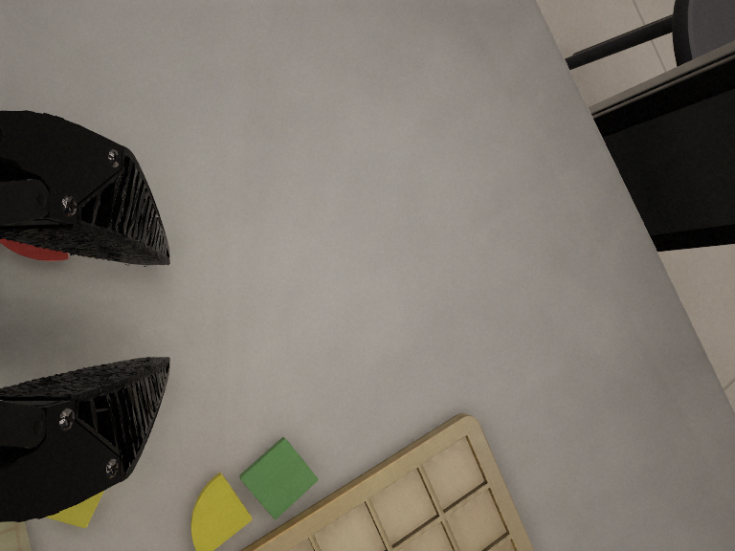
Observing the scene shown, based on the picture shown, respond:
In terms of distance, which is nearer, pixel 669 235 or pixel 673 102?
pixel 673 102

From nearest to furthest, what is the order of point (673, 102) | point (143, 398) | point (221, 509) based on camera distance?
1. point (143, 398)
2. point (221, 509)
3. point (673, 102)

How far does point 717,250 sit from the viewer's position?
4.528 feet

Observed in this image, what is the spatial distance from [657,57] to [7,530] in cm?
153.4

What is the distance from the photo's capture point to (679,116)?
1.445ft

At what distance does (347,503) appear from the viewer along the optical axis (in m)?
0.25

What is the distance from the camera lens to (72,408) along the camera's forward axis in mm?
126

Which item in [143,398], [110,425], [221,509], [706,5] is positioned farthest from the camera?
[706,5]

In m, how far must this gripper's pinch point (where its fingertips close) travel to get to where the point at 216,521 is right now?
0.10

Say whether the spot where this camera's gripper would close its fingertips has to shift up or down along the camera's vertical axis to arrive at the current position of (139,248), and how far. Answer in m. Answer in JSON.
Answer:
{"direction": "up", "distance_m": 0.020}

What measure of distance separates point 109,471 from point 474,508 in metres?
0.19

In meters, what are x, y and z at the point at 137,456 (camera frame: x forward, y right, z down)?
(0.157, -0.065, 0.051)

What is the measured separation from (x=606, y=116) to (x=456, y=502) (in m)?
0.38

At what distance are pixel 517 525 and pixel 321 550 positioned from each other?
10.1 centimetres

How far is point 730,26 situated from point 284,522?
2.858ft

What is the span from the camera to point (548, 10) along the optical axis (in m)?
1.23

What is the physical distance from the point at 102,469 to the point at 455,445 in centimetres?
17.5

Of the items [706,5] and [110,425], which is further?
[706,5]

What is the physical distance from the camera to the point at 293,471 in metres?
0.24

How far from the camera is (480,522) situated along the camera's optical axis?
10.78 inches

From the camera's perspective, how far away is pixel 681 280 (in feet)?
4.38

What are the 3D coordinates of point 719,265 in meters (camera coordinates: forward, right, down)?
(1.380, 0.869, -0.025)

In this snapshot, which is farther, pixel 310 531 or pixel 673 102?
pixel 673 102

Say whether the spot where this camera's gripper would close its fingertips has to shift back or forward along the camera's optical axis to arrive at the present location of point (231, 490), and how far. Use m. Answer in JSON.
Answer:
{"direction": "forward", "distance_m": 0.035}

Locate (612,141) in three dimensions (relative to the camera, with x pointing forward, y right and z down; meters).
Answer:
(0.506, 0.222, -0.122)

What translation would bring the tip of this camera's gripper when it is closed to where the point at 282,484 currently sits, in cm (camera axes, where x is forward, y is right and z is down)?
(4.2, 3.8, 7.8)

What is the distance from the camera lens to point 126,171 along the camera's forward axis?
15.4cm
